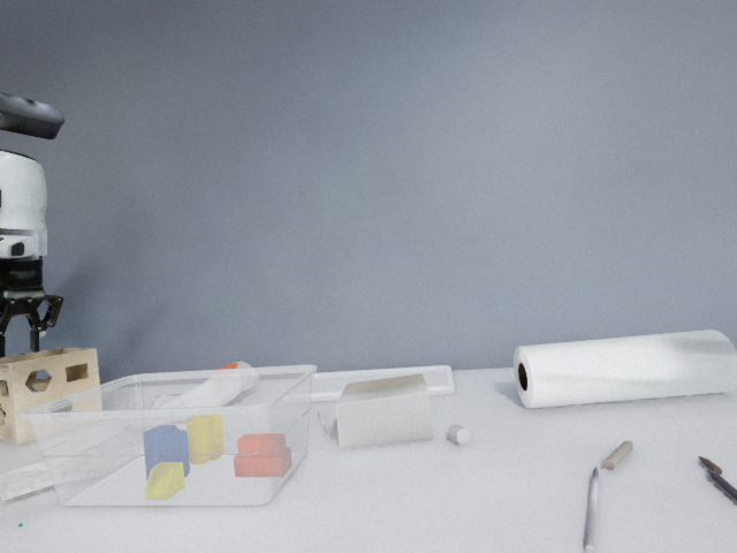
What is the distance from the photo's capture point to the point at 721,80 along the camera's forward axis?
94.0cm

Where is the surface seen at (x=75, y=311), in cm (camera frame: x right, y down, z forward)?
(-78.9, 9.4, 122.8)

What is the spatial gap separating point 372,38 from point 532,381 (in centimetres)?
84.4

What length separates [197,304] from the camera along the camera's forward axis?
116.2 cm

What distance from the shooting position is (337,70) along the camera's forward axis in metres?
1.085

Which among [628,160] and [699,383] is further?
[628,160]

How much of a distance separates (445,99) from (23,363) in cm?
98.6

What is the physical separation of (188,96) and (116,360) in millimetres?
711

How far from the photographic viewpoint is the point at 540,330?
39.88 inches

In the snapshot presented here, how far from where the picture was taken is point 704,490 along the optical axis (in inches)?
17.31

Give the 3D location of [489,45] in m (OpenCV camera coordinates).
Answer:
(0.272, -0.517, 1.021)

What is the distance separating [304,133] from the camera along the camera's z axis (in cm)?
110.3

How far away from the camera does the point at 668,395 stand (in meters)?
0.707

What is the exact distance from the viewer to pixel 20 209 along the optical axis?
773 millimetres

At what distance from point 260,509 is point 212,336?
0.738m

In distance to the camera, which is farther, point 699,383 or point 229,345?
point 229,345

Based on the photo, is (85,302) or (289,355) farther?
(85,302)
